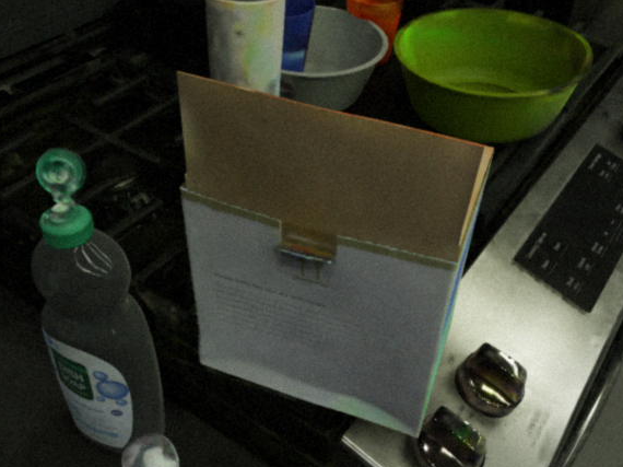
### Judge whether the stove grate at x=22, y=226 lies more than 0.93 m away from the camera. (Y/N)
N

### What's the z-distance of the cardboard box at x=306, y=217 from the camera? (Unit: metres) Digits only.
0.357

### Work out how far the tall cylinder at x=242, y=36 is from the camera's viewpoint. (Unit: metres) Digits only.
0.465

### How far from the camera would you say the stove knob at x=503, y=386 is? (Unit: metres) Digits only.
0.506

